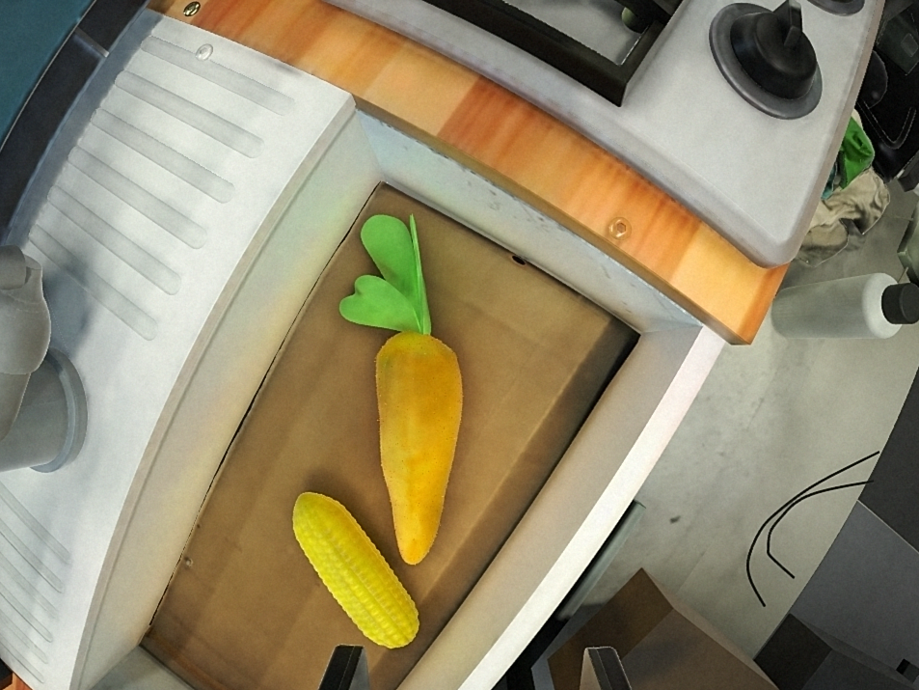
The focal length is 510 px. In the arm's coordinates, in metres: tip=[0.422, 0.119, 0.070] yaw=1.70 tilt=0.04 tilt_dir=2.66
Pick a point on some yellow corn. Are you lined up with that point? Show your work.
Yellow corn: at (377, 615)
Where the gripper would land: (468, 515)
Error right in the image: about -0.043 m
Error up in the image: about -0.043 m
Image right, in the arm's axes = (cos(yaw), sin(yaw)) = (cos(1.70), sin(1.70)) = (-0.129, 0.992)
Image up, in the arm's axes = (-sin(yaw), cos(yaw)) = (-0.992, -0.129)
Move = error right * image right + error up * image up = -0.043 * (-0.129, 0.992) + (-0.043) * (-0.992, -0.129) = (0.048, -0.037) m
Goal = tip + move = (0.422, 0.119) + (0.048, -0.037) = (0.470, 0.082) m
Length of the move = sqrt(0.048^2 + (-0.037)^2) = 0.061 m
Lined up (within 0.02 m)? 0.061 >= 0.02, so no
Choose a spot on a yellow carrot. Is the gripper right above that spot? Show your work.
Yellow carrot: at (432, 406)
Where the gripper would land: (468, 515)
Error right in the image: about -0.015 m
Error up in the image: about 0.057 m
Image right, in the arm's axes = (cos(yaw), sin(yaw)) = (cos(1.70), sin(1.70)) = (-0.129, 0.992)
Image up, in the arm's axes = (-sin(yaw), cos(yaw)) = (-0.992, -0.129)
Move = error right * image right + error up * image up = -0.015 * (-0.129, 0.992) + 0.057 * (-0.992, -0.129) = (-0.055, -0.022) m
Goal = tip + move = (0.422, 0.119) + (-0.055, -0.022) = (0.367, 0.097) m
Length of the move = sqrt((-0.055)^2 + (-0.022)^2) = 0.059 m
Lined up (within 0.02 m)? 0.059 >= 0.02, so no
